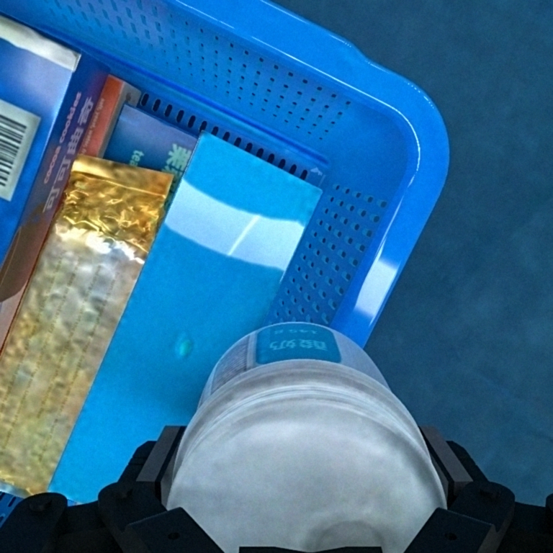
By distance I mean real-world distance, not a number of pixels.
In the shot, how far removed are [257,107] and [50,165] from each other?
0.120 metres

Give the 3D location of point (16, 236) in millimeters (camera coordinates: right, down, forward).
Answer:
(-121, -19, 282)

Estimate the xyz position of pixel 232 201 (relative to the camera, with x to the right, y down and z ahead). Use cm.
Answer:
(-1.7, -2.9, 23.6)

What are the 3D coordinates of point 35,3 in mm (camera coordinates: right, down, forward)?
(-131, -149, 330)

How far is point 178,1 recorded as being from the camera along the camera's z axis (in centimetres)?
25.7

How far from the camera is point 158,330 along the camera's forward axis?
0.244m

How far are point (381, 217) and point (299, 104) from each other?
0.075 m

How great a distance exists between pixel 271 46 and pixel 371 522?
0.198 meters

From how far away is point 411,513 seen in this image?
146mm

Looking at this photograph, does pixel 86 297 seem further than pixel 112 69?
No

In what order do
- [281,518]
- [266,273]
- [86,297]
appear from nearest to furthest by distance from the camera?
[281,518] < [266,273] < [86,297]

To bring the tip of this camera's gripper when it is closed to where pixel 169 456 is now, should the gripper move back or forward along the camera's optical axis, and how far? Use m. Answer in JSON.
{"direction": "back", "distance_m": 0.027}

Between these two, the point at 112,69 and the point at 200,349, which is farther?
the point at 112,69

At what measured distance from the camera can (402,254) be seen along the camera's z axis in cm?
27.9

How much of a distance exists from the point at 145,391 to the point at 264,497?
11.6 cm

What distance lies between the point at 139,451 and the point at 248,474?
2.06 inches

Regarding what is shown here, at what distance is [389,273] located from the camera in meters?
0.281

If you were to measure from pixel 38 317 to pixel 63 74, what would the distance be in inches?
4.55

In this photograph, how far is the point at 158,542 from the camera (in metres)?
0.123

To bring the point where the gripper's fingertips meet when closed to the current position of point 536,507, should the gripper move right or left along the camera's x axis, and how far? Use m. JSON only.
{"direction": "right", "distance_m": 0.058}

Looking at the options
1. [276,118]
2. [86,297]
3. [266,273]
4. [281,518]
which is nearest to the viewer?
[281,518]

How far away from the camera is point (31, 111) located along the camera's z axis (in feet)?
0.873

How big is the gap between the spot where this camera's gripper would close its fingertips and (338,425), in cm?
6.0

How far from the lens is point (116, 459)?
0.833 ft

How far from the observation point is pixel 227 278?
24.1cm

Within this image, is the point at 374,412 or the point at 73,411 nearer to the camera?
the point at 374,412

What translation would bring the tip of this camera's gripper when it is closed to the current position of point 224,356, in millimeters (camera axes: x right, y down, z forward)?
(-26, -29, 13)
